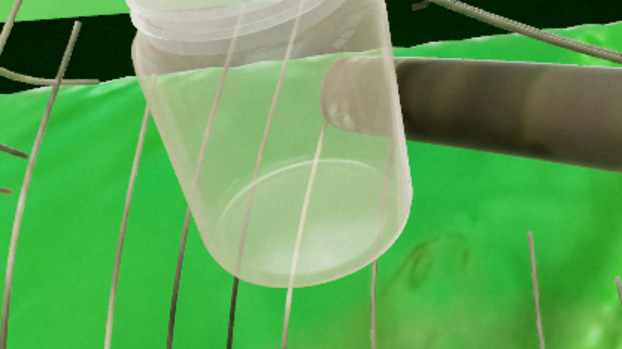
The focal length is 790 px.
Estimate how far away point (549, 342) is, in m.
0.254
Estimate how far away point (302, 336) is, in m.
0.263
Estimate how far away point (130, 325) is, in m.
0.271
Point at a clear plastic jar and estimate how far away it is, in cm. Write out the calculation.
Location: (252, 149)
Edge pixels: (155, 125), (394, 65)
Size in pixels = √((394 - 155)² + (125 - 65)²) = 246 px
Real size ≈ 5.1 cm
Depth = focal length × real size / size in pixels = 790 × 5.1 / 246 = 16.4 cm
